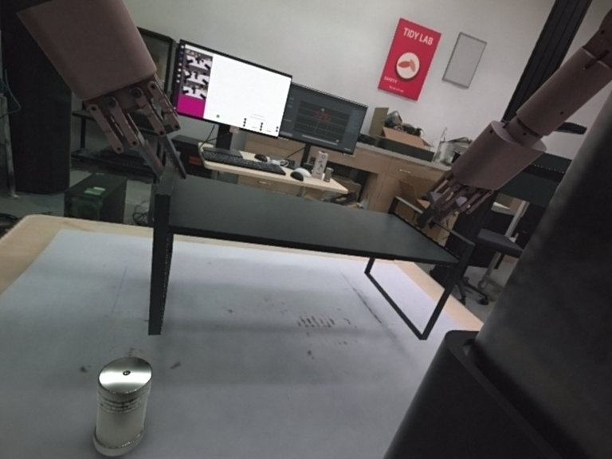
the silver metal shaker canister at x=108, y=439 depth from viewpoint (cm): 29.2
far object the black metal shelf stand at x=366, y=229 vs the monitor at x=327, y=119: monitor
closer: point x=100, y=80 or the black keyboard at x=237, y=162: point x=100, y=80
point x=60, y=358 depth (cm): 37.7
